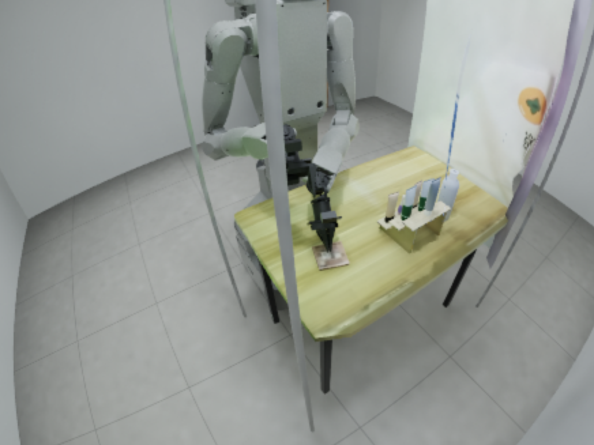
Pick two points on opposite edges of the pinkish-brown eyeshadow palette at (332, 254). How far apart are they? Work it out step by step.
Physical size ≈ 9.7 cm
Opposite edges: (316, 258), (345, 252)
Size in pixels = √((345 - 316)² + (258 - 252)²) = 30 px
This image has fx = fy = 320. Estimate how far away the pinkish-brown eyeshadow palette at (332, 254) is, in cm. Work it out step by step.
Depth = focal length × physical size / size in pixels = 320 × 9.7 / 30 = 103.5 cm
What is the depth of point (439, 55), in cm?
119.9
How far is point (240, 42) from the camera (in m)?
0.866
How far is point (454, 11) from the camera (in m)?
1.023
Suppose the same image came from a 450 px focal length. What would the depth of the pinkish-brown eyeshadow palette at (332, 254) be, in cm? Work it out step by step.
Depth = focal length × physical size / size in pixels = 450 × 9.7 / 30 = 145.5 cm
